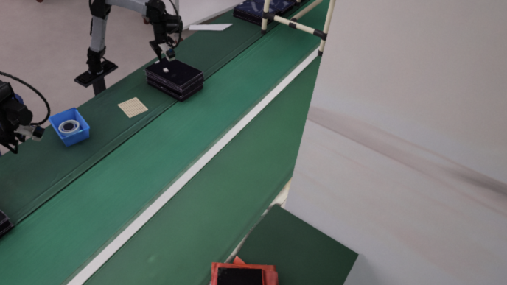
Q: Does the small blue box @ (x=59, y=117) fit in 0.8 feet of space side to side? Reply YES or NO.
A: YES.
Q: Quick one: depth of the small blue box @ (x=59, y=117)?
A: Its depth is about 5.9 feet.
